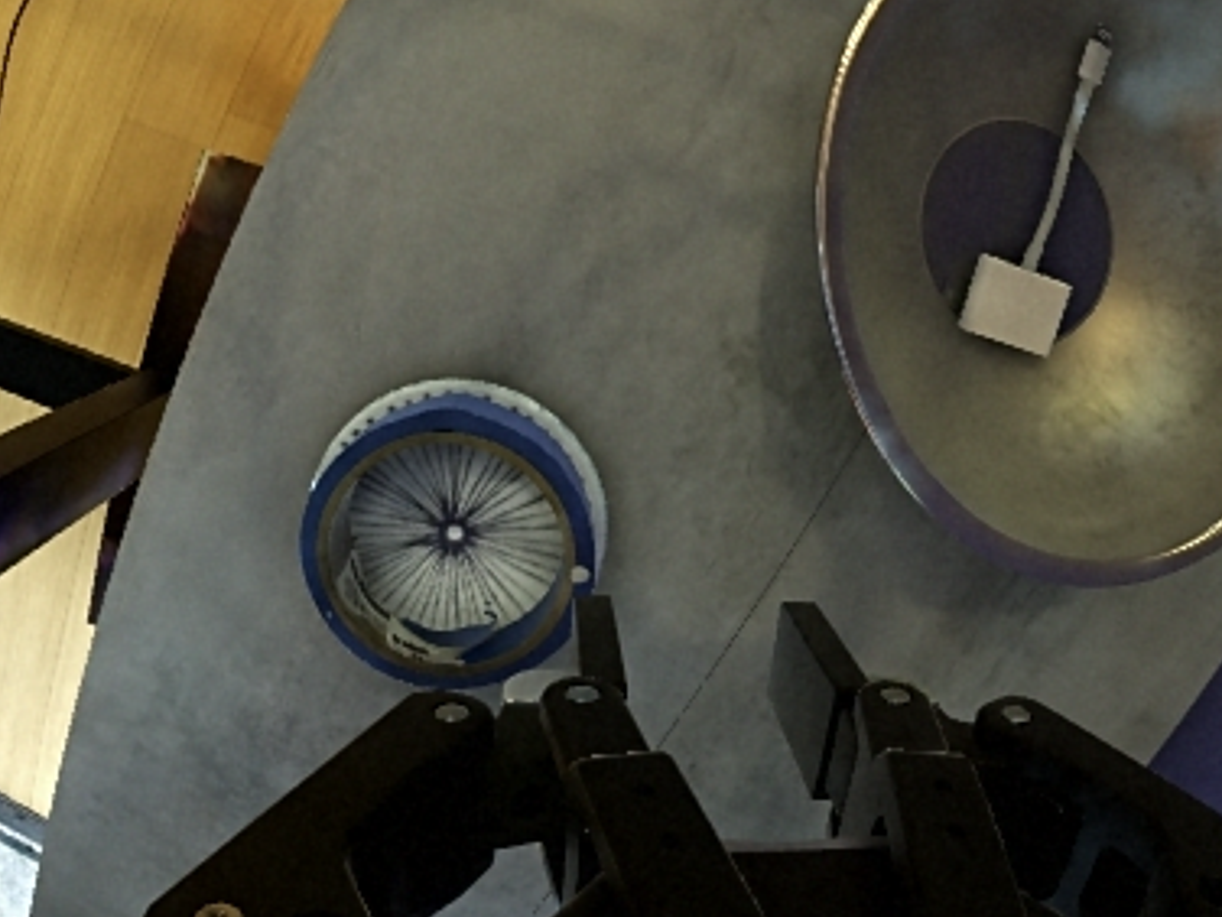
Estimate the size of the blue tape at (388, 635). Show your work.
True size ≈ 9.7 cm
Edge pixels: (349, 650), (557, 442)
Apparent size = √((557 - 349)² + (650 - 442)²) = 294 px
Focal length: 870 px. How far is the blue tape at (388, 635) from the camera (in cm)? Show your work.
Distance = focal length × true size / apparent size = 870 × 9.7 / 294 = 28.7 cm
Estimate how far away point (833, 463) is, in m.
0.286
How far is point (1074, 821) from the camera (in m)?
0.105
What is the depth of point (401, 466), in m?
0.289
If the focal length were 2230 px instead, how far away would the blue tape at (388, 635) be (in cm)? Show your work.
Distance = focal length × true size / apparent size = 2230 × 9.7 / 294 = 73.6 cm
